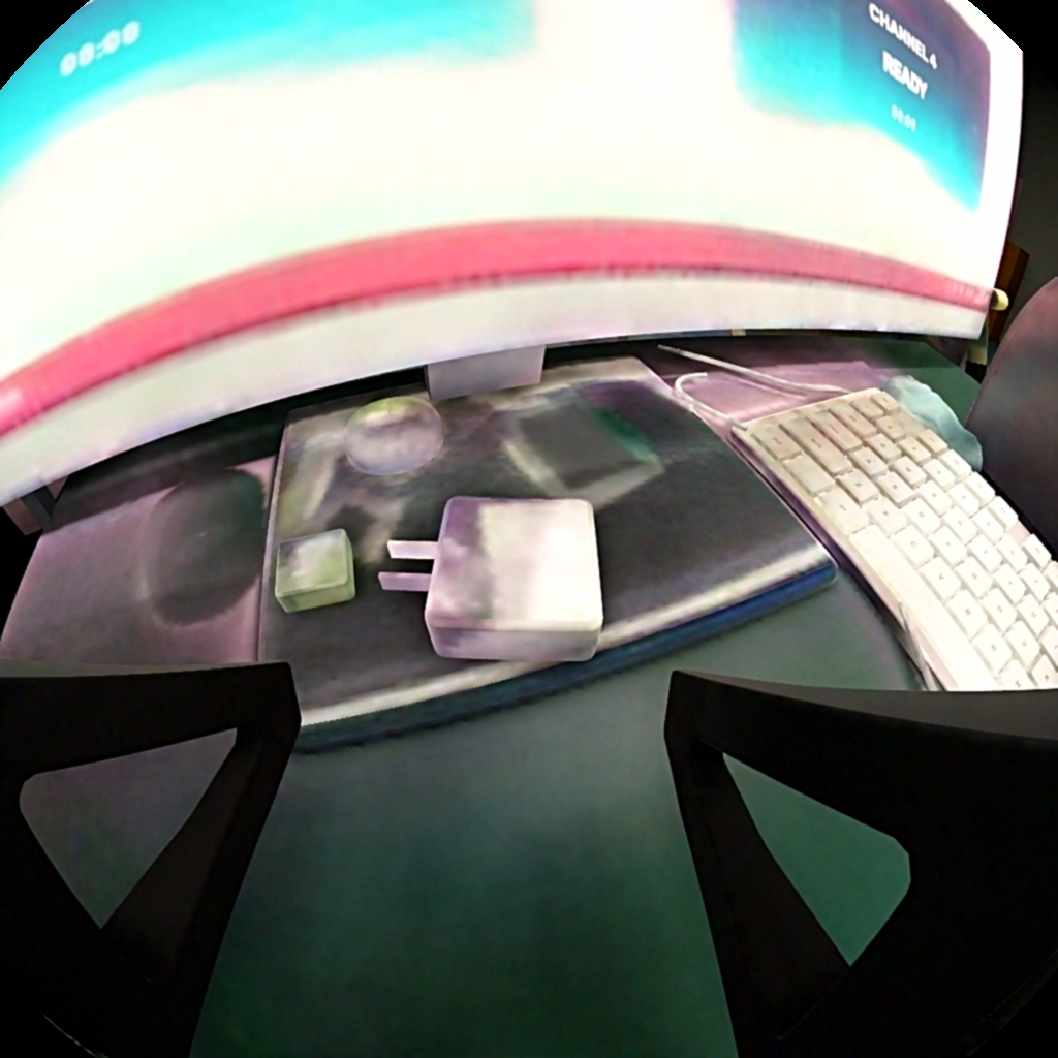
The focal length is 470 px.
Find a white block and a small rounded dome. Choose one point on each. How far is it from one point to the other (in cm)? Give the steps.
White block: pixel (487, 566), depth ≈ 12.6 cm
Small rounded dome: pixel (391, 449), depth ≈ 17.3 cm
Gap in the image plane ≈ 5.8 cm
Depth gap = 17.3 − 12.6 = 4.7 cm
Straight-line distance = √(gap in the image plane² + depth gap²) = √(5.8² + 4.7²) = 7.5 cm
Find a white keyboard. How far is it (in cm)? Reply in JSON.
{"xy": [859, 466], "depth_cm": 18.4}
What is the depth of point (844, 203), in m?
0.101
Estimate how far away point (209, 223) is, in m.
0.063
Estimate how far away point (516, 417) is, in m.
0.208
